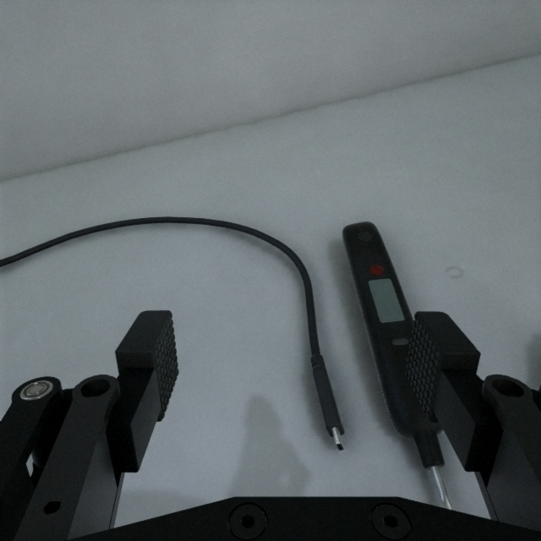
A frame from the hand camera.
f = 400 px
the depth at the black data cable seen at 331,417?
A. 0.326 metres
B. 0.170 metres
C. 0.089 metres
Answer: B. 0.170 metres
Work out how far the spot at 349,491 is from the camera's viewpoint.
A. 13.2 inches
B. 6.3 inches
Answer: B. 6.3 inches
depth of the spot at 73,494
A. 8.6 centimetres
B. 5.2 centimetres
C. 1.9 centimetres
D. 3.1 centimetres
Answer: B. 5.2 centimetres
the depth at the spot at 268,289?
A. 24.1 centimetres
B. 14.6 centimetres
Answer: A. 24.1 centimetres
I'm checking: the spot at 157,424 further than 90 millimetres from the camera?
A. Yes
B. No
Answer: A. Yes
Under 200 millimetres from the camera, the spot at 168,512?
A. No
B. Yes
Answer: B. Yes
